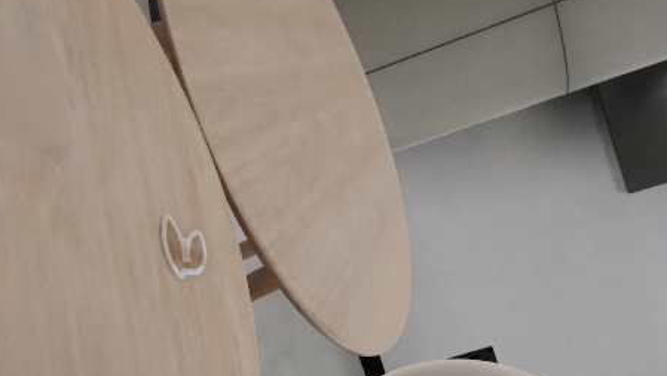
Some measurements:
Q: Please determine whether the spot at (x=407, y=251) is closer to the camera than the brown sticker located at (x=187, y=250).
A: no
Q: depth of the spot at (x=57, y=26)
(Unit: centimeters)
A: 50 cm
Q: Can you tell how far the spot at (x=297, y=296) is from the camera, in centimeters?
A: 72 cm
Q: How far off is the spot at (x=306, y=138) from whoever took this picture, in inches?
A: 37 in
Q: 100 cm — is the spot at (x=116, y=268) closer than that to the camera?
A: yes
